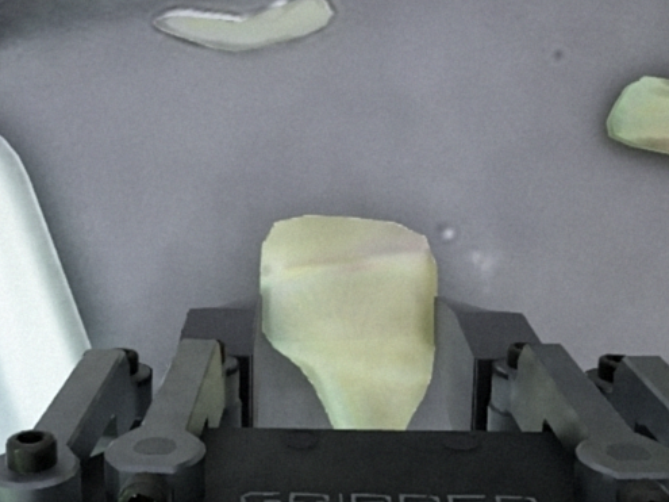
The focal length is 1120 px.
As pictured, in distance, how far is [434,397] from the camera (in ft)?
0.920

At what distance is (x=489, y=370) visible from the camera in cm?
17.7

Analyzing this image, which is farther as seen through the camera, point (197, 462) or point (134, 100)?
point (134, 100)

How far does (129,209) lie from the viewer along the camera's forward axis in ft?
0.915

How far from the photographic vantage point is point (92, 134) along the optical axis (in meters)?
0.279

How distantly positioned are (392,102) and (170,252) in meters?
0.068

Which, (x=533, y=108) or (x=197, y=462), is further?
(x=533, y=108)

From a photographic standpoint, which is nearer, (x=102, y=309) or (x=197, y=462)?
(x=197, y=462)

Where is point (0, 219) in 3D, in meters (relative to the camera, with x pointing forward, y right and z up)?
(0.261, -0.079, 0.007)

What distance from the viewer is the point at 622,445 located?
0.127 metres

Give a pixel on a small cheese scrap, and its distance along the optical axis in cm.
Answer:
(629, 122), 27.7 cm

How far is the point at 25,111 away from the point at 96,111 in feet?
0.060

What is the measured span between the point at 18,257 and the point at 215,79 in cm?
6.6

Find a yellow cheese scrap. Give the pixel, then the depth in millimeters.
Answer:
(372, 286), 231 millimeters

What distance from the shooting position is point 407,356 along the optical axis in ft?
0.757

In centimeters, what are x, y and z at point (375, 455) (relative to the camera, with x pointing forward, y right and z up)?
(13.8, 0.5, -2.5)

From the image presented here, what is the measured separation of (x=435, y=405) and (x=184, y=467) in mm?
166

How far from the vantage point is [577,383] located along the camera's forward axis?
0.476 feet

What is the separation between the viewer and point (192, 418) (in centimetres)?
13.3
